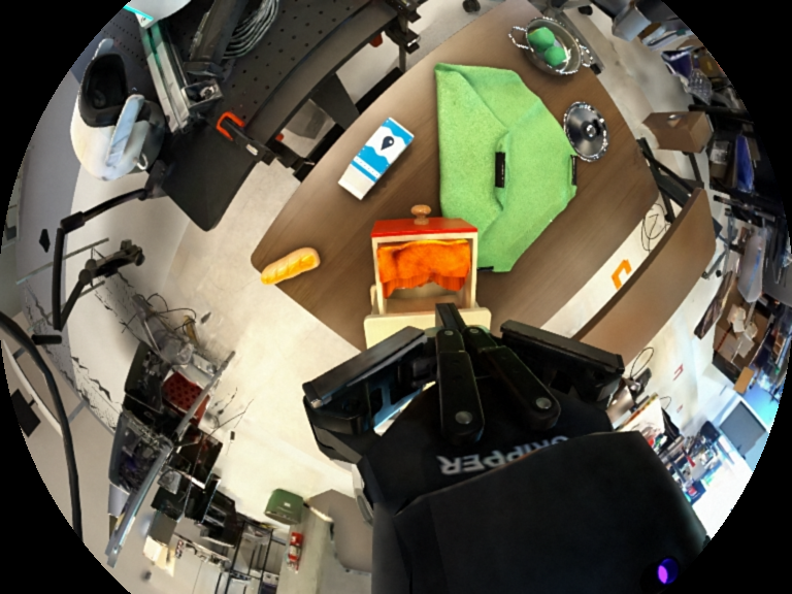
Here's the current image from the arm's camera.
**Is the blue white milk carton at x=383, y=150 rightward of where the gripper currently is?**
no

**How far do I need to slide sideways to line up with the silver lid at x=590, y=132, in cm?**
right by 27.0

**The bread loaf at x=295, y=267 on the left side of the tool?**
yes

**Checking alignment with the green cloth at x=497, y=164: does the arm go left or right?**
right

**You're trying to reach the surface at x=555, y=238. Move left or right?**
right

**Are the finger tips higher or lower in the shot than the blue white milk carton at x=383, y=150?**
lower

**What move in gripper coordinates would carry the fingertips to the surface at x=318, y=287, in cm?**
left by 14.5, down by 6.0, forward by 23.6

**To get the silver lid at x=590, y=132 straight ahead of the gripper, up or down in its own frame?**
up

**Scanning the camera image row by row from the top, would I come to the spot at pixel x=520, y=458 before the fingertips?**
no

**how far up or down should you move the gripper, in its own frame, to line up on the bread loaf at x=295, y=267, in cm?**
down by 2.1

